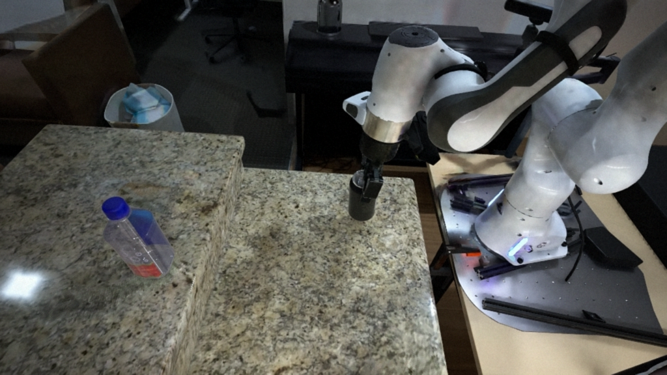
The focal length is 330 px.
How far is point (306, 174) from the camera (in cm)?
93.4
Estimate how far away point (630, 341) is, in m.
0.721
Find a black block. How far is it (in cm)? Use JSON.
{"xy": [602, 253], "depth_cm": 82.6}
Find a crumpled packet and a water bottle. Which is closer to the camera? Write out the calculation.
Crumpled packet: at (146, 101), depth ~ 200.3 cm
Water bottle: at (155, 256), depth ~ 53.9 cm
Depths: 53.9 < 200.3
Closer to the camera: water bottle
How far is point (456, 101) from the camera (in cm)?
44.5
